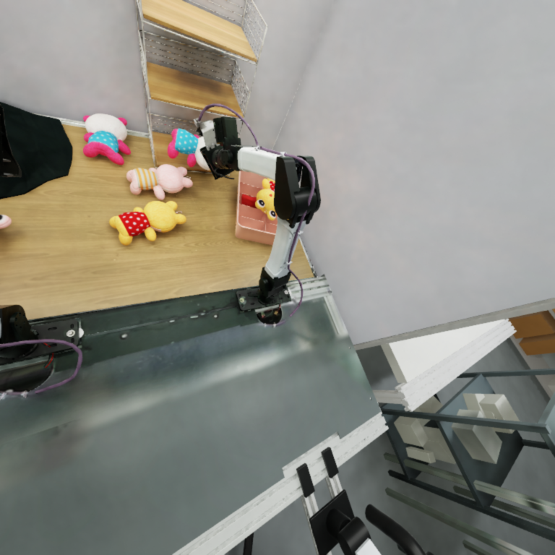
the yellow stuffed toy seen at (137, 222) camera range:
0.65 m
distance from camera to the pink stuffed toy seen at (171, 183):
0.76 m
the wooden shelf seen at (164, 84) camera distance:
0.68 m
the point at (546, 16) ↔ the pink stuffed toy seen at (171, 183) distance:
0.93 m
sensor-to-point at (8, 254) distance:
0.55 m
dist the point at (8, 254) to the yellow stuffed toy seen at (137, 222):
0.30 m
estimated depth of the point at (409, 68):
0.56 m
